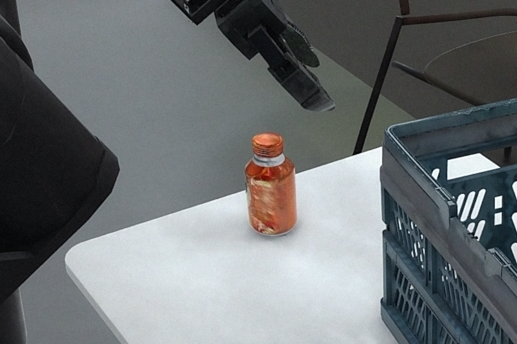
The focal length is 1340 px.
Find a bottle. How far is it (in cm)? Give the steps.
Pixel: (275, 197)
Endpoints: (245, 195), (296, 193)
Size in pixels = sqrt((296 - 245)**2 + (195 - 193)**2) = 51 px
Physical size ~ 6.5 cm
Depth = focal length * physical size / size in pixels = 1340 * 6.5 / 51 = 170.8 cm
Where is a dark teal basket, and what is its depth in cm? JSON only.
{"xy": [490, 303], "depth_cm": 125.5}
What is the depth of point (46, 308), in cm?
297.8
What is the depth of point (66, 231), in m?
0.724
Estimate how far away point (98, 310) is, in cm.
163.8
